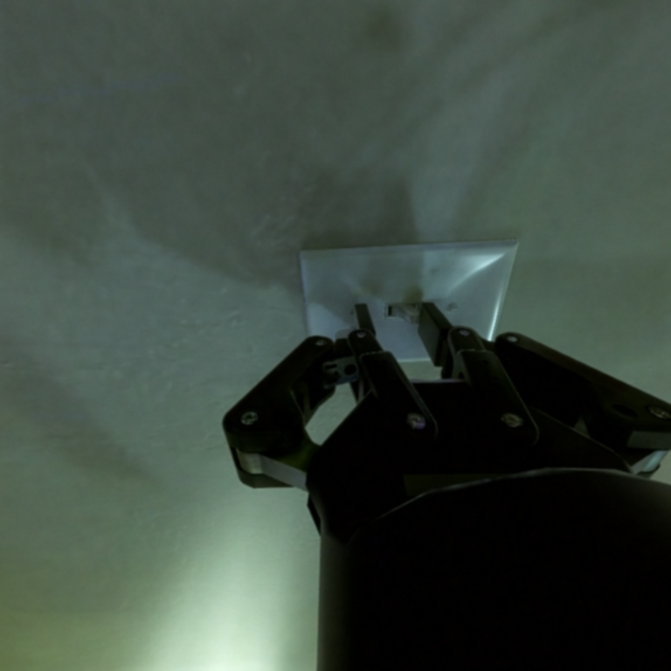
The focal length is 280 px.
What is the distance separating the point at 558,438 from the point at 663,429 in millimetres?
29

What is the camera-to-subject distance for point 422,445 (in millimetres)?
70

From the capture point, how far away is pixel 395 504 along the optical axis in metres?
0.062

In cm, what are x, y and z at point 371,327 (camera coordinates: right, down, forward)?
(1.8, -0.4, 13.6)

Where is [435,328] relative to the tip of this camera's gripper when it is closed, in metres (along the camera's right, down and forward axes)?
(0.015, 0.007, -0.031)

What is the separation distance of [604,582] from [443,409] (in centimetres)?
5.8

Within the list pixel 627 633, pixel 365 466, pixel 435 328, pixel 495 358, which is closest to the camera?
pixel 627 633

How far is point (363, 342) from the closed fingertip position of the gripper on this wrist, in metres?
0.060

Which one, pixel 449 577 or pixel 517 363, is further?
pixel 517 363

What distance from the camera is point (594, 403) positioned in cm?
8.6

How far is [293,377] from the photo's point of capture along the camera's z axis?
0.326 ft

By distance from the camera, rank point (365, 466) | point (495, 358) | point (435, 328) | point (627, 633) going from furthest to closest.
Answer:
point (435, 328)
point (495, 358)
point (365, 466)
point (627, 633)

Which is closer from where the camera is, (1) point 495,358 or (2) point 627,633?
(2) point 627,633

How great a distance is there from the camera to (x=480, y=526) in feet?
0.121

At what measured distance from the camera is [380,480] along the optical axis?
0.067 m

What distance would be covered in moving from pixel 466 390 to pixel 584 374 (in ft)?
0.138

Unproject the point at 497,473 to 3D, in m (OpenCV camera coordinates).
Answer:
(0.039, 0.033, 0.068)

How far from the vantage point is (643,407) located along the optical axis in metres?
0.083

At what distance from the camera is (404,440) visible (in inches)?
2.80

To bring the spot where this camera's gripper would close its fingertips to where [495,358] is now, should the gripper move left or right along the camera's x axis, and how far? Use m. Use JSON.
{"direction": "right", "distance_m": 0.022}

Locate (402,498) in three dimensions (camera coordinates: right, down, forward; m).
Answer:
(0.015, 0.037, 0.063)

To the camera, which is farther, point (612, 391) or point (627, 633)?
point (612, 391)

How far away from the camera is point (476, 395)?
0.277ft

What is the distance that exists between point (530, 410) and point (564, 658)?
0.238 ft

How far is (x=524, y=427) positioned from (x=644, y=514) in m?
0.038

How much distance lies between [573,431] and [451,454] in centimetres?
3.8
